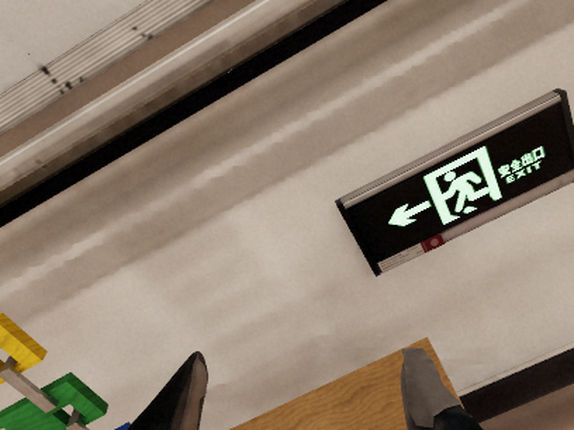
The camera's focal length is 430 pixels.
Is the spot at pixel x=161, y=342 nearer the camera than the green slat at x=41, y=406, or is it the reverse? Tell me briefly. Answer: The green slat at x=41, y=406.
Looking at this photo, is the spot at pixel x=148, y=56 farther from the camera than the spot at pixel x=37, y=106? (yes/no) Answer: Yes
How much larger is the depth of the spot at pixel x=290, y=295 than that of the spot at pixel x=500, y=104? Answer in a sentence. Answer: It's 5.8 inches deeper.
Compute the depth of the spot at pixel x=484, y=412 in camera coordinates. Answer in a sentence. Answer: I'd say 37.7 inches.
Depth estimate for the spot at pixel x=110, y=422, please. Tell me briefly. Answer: About 35.6 inches.
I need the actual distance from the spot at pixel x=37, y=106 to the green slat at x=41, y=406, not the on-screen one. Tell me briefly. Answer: Roughly 7.4 inches in a straight line.
